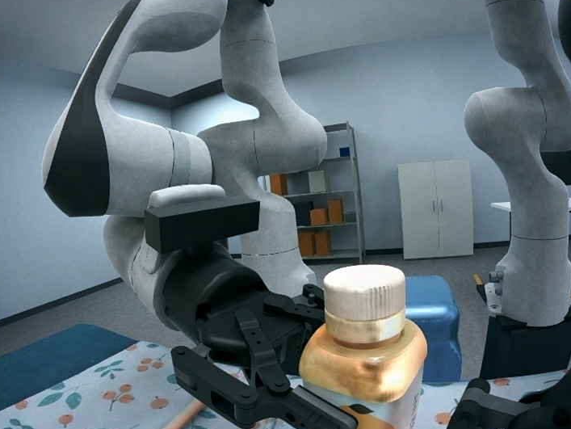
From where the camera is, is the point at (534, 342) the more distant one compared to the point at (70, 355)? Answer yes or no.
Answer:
No
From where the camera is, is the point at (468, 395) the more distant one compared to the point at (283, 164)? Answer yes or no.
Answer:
No
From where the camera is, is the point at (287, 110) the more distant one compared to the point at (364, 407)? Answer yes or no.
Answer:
Yes
